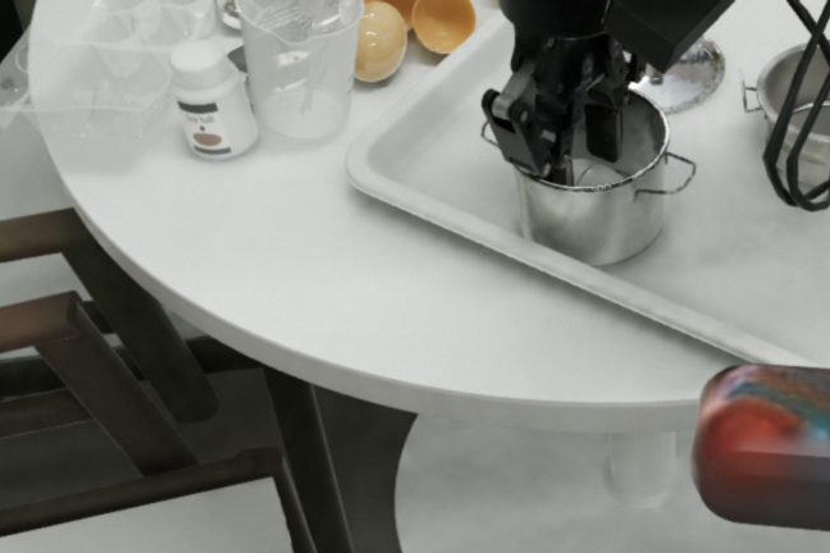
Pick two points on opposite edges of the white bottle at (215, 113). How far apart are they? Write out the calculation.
Real span ≈ 4.5 cm
Edges: (182, 123), (249, 103)
Span in the image = √((249 - 182)² + (123 - 103)²) = 70 px
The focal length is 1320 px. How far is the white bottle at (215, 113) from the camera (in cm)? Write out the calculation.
Depth = focal length × real span / span in the image = 1320 × 4.5 / 70 = 84.9 cm
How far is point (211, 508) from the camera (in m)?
1.09
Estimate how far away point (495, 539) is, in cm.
153.2
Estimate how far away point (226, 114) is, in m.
0.85
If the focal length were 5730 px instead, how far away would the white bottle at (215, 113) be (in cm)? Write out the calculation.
Depth = focal length × real span / span in the image = 5730 × 4.5 / 70 = 368.4 cm
